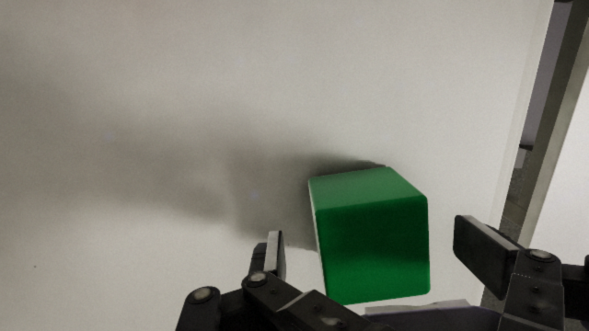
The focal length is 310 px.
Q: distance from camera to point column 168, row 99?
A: 167 mm
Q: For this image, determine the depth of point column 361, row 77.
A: 166 mm
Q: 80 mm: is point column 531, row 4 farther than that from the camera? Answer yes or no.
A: Yes
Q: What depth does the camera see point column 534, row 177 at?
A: 380 mm
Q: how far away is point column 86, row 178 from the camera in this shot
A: 179 mm
